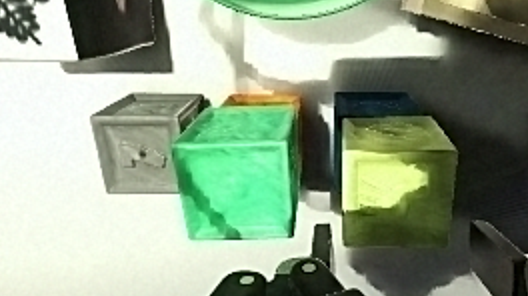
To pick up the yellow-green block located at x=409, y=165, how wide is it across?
roughly 0.052 metres
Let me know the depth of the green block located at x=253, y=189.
roughly 0.173 metres
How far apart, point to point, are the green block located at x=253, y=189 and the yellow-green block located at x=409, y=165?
roughly 0.076 metres
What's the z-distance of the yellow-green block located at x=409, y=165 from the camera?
roughly 0.170 metres
